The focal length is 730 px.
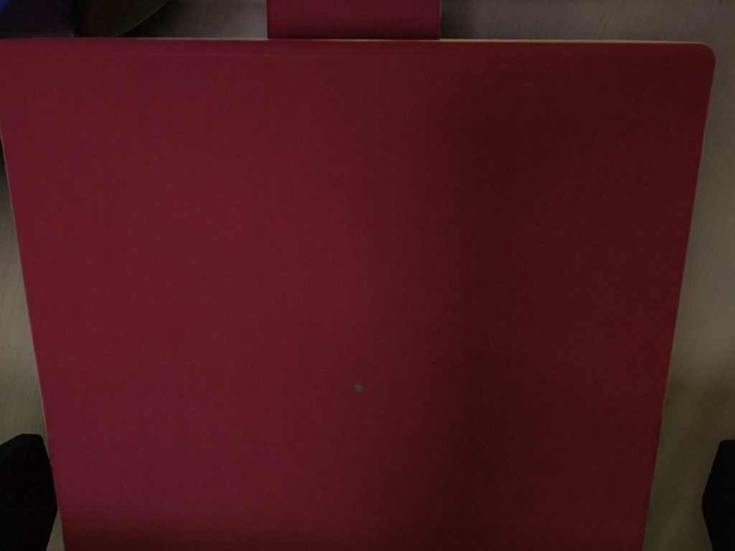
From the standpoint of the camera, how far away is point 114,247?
7.8 cm

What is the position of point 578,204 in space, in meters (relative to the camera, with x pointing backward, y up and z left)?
(-0.075, 0.007, -0.022)

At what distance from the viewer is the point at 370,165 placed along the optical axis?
74 mm

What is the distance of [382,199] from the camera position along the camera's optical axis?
76 millimetres

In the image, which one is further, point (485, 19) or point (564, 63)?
point (485, 19)

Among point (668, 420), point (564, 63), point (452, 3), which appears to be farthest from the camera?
point (668, 420)

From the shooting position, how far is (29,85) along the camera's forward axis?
7.3 cm

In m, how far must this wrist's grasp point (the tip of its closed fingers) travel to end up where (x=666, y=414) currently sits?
0.058

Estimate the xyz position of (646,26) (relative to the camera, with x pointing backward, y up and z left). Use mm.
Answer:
(-112, 38, -43)

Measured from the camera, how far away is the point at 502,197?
7.5 centimetres

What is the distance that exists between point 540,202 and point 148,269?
0.042 metres

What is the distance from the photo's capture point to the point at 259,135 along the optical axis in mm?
74

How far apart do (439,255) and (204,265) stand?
0.025 meters

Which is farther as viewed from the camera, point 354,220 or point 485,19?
point 485,19

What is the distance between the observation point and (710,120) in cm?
11.6

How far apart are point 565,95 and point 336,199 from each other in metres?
0.025

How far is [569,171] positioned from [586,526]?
43mm

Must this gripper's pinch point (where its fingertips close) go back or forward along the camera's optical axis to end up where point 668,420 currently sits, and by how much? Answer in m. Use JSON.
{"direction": "forward", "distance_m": 0.024}

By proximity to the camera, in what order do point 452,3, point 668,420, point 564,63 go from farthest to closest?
point 668,420
point 452,3
point 564,63

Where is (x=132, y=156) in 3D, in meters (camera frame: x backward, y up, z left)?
(-0.075, 0.012, 0.024)

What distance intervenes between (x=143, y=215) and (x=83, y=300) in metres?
0.012

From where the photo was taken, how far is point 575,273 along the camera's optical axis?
7.8cm

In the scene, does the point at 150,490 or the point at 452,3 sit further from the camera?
the point at 452,3

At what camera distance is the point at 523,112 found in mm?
72

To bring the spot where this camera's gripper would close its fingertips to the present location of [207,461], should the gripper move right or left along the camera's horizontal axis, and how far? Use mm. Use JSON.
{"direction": "left", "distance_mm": 21}

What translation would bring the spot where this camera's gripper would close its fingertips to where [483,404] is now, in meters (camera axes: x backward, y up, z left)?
(0.027, 0.014, -0.012)
